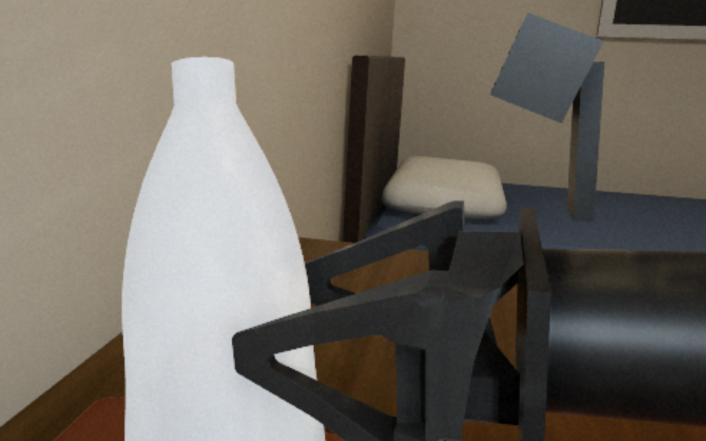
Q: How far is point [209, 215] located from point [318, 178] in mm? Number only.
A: 1214
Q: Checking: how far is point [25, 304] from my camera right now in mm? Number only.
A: 454
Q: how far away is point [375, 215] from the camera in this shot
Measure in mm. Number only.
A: 2073
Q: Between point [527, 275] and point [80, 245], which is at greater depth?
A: point [80, 245]
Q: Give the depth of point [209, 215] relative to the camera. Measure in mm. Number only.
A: 214
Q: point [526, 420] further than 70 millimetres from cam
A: Yes.
